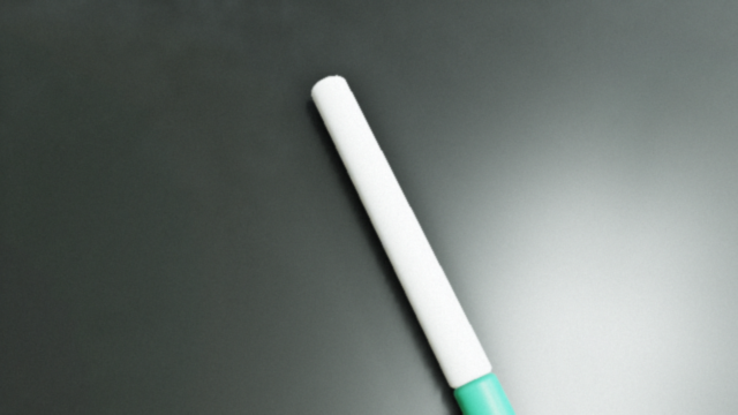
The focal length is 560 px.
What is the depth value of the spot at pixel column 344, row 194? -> approximately 22.1 centimeters
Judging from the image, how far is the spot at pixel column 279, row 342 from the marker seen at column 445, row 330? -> approximately 5.9 centimeters
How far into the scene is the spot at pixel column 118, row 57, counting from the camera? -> approximately 24.4 centimeters
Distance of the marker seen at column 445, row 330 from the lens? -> approximately 18.6 centimeters
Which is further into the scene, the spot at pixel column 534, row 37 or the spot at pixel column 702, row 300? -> the spot at pixel column 534, row 37
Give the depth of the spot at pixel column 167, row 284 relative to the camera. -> approximately 20.5 centimeters
